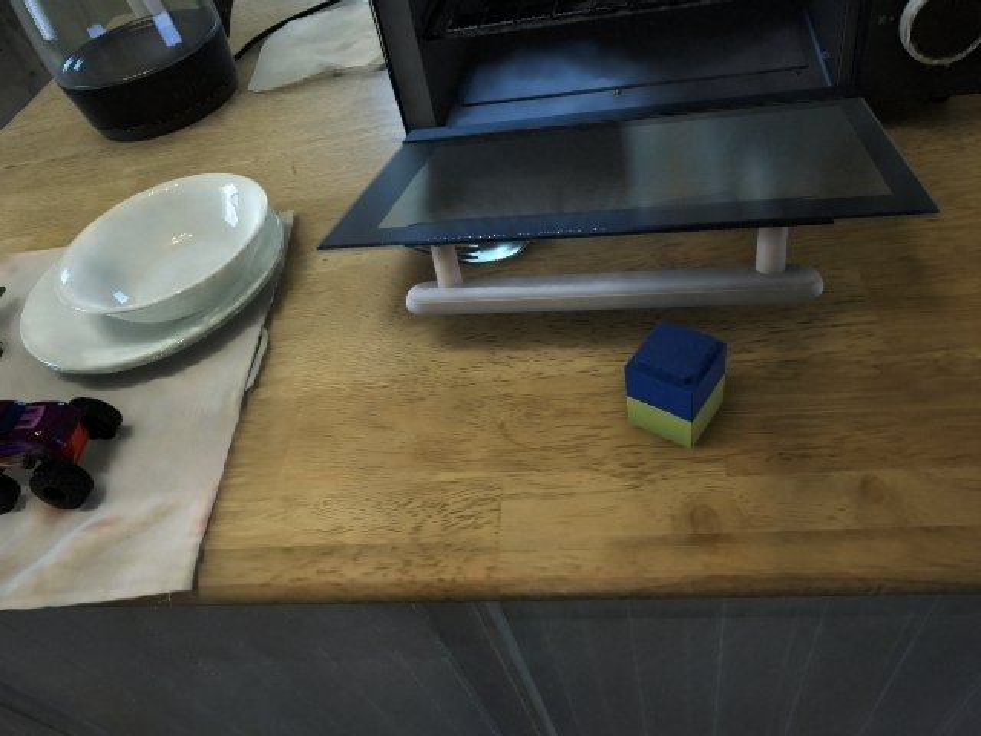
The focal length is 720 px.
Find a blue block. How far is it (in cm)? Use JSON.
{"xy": [687, 367], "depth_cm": 29.8}
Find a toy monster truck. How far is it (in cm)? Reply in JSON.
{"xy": [52, 483], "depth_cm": 34.9}
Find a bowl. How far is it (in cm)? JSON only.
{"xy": [135, 278], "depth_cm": 47.8}
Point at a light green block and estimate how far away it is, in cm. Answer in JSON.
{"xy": [684, 436], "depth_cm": 31.8}
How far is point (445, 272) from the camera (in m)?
0.368
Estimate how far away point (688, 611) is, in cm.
39.1
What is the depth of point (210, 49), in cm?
63.8
